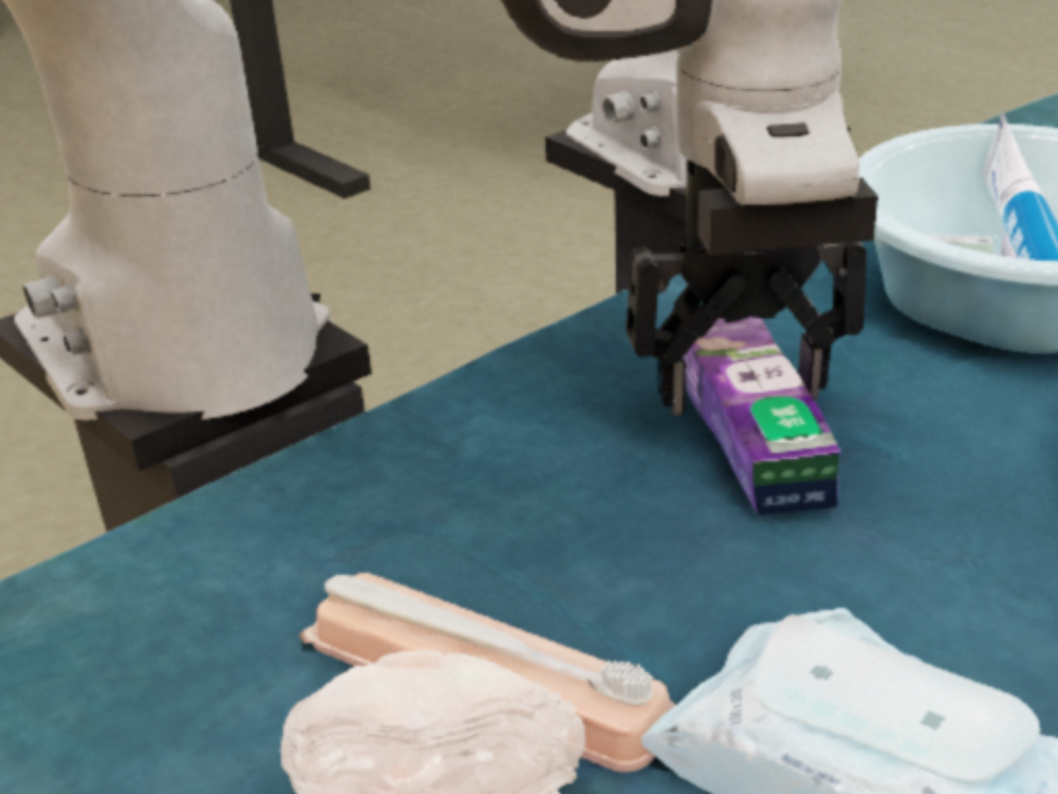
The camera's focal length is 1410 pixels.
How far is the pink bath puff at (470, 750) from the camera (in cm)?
59.1
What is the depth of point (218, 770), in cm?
66.2
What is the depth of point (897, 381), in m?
0.957
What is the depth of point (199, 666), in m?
0.718
